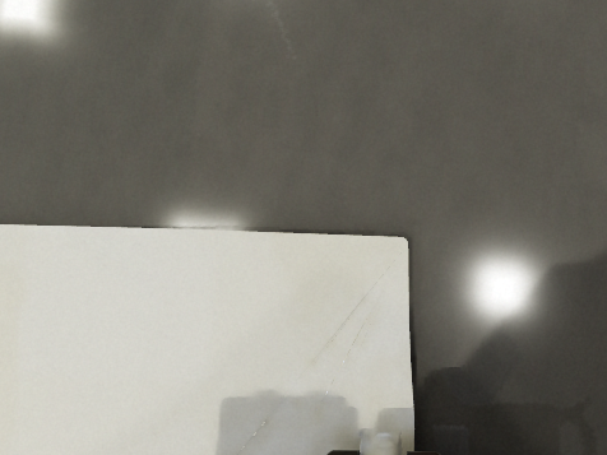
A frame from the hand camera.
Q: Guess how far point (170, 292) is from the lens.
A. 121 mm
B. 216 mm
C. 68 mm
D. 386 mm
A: A.
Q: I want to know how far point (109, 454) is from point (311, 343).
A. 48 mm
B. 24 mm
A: A.
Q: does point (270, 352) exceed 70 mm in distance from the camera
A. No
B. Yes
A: B.
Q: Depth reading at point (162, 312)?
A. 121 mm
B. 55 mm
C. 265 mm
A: A.
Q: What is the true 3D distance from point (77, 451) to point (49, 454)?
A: 6 mm.
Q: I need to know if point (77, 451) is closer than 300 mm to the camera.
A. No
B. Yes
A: B.
